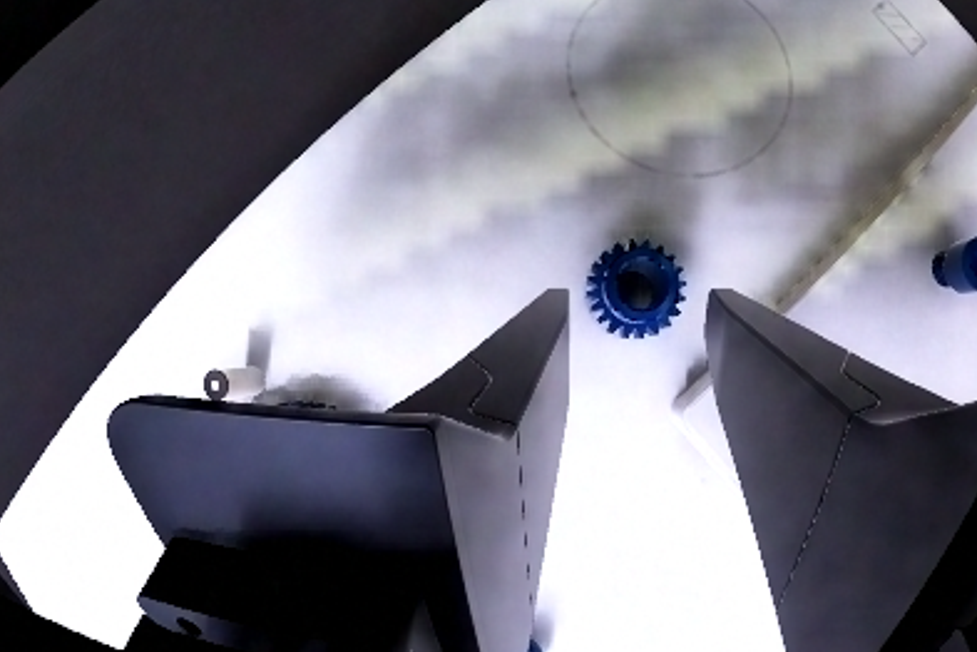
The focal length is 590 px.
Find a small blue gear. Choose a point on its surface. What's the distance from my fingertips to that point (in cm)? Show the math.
Where the fingertips would meet: pixel (638, 315), depth ≈ 10.9 cm
Small blue gear: pixel (645, 260), depth ≈ 12.2 cm
Forward = object depth - fingertip depth = 12.2 - 10.9 = 1.3 cm
Right of the fingertips ≈ 0.3 cm
Down from the fingertips ≈ -1.1 cm
Total distance = √(forward² + right² + down²) = √(1.3² + 0.3² + (-1.1)²) = 1.7 cm
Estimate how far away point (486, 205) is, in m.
0.14
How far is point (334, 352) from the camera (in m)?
0.14
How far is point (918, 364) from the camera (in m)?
0.12
